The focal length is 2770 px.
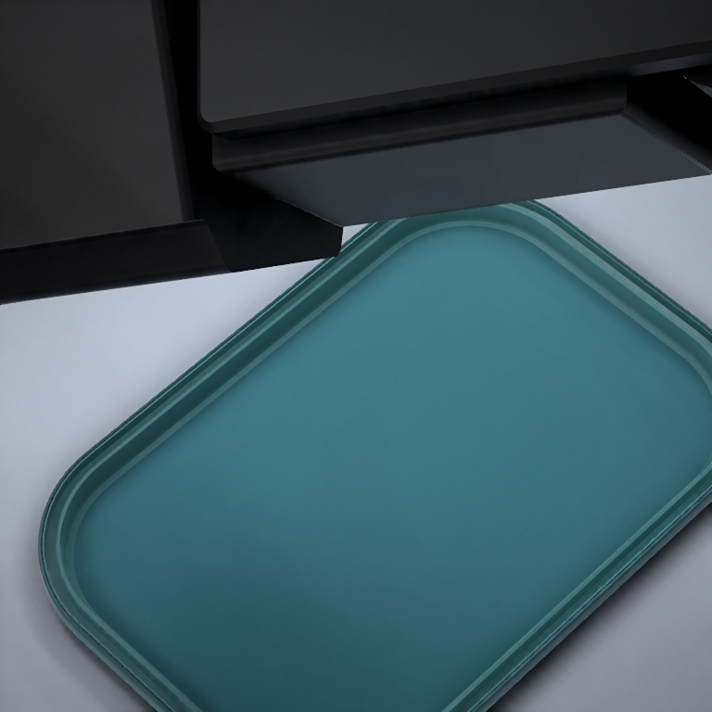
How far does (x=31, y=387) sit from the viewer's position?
104.5 centimetres

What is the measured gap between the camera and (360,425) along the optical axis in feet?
3.383

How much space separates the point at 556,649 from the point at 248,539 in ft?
0.389

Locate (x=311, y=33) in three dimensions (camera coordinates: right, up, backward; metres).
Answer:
(-0.010, 0.071, -0.606)

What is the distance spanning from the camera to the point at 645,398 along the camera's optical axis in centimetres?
103.8

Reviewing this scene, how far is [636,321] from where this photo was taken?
3.471 feet

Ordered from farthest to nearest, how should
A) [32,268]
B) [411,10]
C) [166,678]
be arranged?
[166,678], [32,268], [411,10]

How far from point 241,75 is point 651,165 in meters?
0.094

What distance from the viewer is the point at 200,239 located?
0.630m

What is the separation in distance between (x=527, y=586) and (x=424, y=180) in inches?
15.12

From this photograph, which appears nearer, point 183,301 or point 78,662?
point 78,662

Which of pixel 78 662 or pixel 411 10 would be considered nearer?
pixel 411 10

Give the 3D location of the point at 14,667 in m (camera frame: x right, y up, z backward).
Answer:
(-0.121, -0.110, -0.977)

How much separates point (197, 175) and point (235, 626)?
0.384m

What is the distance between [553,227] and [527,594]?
0.159 m

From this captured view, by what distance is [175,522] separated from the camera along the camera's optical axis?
100.9cm

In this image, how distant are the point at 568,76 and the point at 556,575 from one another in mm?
439

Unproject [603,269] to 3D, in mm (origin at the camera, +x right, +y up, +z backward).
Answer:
(95, 33, -1060)

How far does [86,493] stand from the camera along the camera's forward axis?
3.326 ft

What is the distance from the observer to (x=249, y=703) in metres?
0.966

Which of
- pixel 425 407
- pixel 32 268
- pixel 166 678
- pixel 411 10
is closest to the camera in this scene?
pixel 411 10

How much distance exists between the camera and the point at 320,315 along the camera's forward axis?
3.480 ft

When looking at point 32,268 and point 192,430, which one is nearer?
point 32,268
